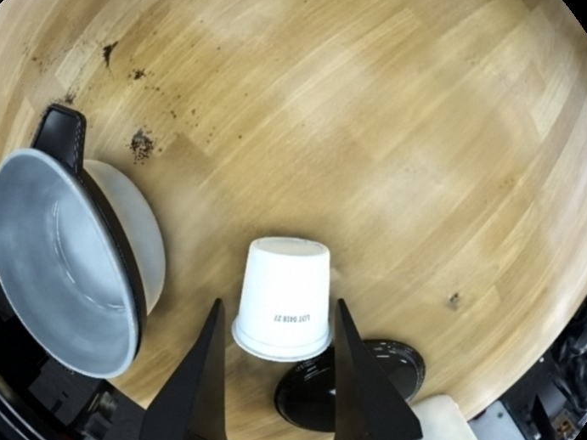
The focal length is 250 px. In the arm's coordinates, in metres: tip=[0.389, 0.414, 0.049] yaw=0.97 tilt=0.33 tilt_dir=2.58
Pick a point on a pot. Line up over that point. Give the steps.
Pot: at (87, 267)
Going straight down, the gripper lands at: (280, 295)
Error right in the image ~ -0.135 m
Error up in the image ~ 0.011 m
Image right, in the arm's axes = (cos(yaw), sin(yaw)) = (cos(0.97), sin(0.97)) = (0.565, 0.825)
Image up, in the arm's axes = (-sin(yaw), cos(yaw)) = (-0.825, 0.565)
Move = error right * image right + error up * image up = -0.135 * (0.565, 0.825) + 0.011 * (-0.825, 0.565) = (-0.085, -0.105) m
New position = tip + move = (0.389, 0.414) + (-0.085, -0.105) = (0.304, 0.309) m
Distance to move = sqrt((-0.085)**2 + (-0.105)**2) = 0.135 m
Already lined up (within 0.02 m)? 0.135 >= 0.02, so no
